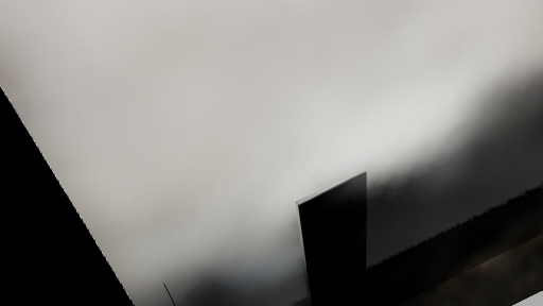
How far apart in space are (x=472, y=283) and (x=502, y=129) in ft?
1.634

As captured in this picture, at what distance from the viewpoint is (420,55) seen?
0.840m

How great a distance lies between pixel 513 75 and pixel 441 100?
0.463 feet

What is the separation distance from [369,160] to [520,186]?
1.538 ft

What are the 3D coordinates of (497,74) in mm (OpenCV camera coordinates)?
(365, -126, 948)

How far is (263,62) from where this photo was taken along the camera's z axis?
72.8 centimetres

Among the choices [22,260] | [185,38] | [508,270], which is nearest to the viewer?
[185,38]

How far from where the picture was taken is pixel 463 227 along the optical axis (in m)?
1.267

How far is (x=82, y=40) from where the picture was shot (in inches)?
23.97

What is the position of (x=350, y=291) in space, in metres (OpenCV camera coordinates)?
(0.166, 0.291, 1.239)

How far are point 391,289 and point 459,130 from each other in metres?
0.471

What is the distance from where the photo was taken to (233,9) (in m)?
0.659

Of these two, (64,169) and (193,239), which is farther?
(193,239)

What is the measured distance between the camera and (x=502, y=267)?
4.681 feet

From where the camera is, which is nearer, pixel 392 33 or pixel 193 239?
pixel 392 33

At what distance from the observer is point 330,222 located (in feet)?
3.356

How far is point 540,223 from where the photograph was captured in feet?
4.671

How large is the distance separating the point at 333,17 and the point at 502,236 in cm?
88.0

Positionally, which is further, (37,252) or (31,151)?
(37,252)

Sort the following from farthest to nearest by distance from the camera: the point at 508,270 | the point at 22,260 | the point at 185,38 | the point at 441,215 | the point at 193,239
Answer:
1. the point at 508,270
2. the point at 441,215
3. the point at 193,239
4. the point at 22,260
5. the point at 185,38

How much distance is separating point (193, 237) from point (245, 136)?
0.658 ft

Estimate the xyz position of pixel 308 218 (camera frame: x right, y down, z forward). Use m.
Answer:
(0.061, 0.109, 0.980)

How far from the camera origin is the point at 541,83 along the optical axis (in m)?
1.017
